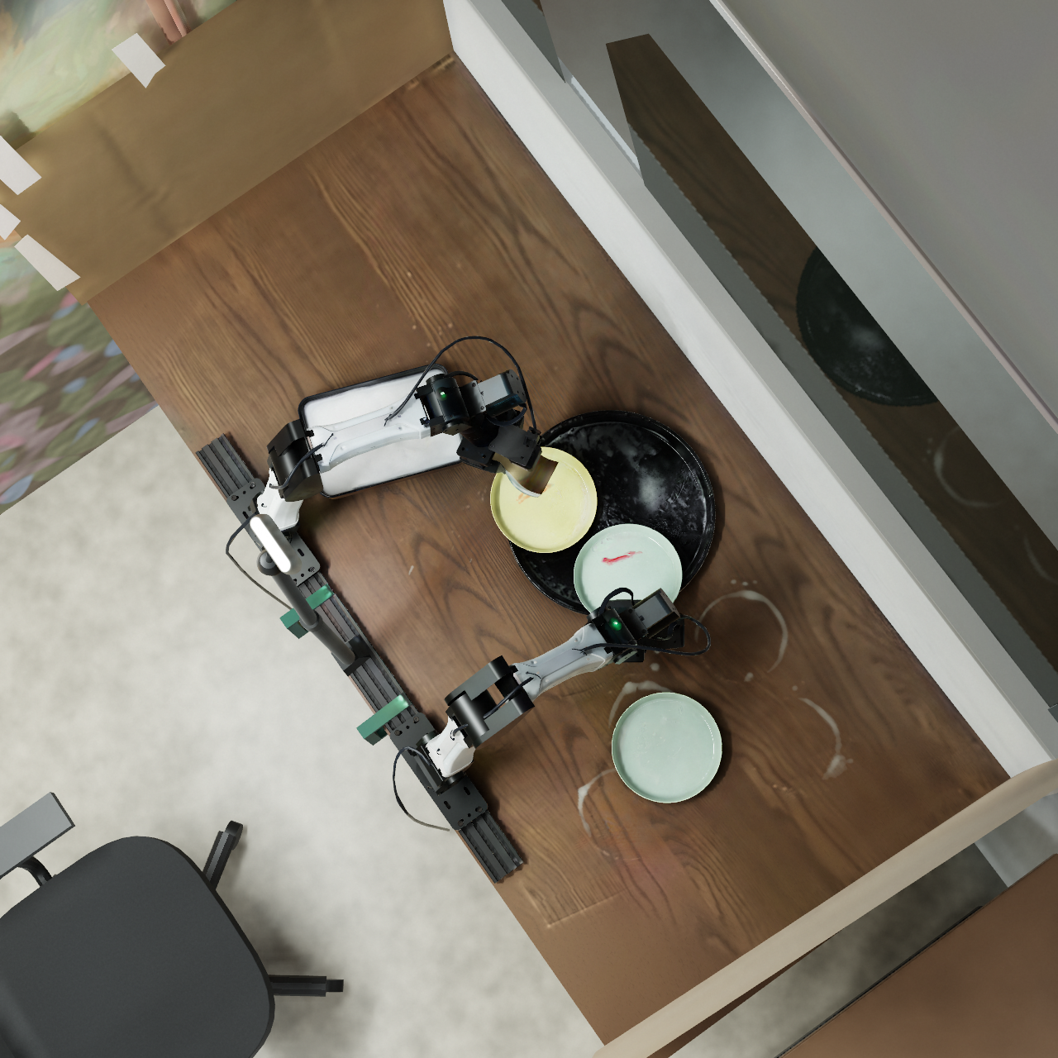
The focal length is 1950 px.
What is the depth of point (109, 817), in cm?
405.0
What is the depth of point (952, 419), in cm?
243.6
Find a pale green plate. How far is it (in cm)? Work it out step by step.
Location: (669, 767)
Endpoints: (611, 747), (722, 747)
Size in pixels = 722 - 611 = 111 px
Real size ≈ 18.5 cm
Distance = focal length · real size / size in pixels = 1950 · 18.5 / 111 = 325.0 cm
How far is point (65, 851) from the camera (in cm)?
404.0
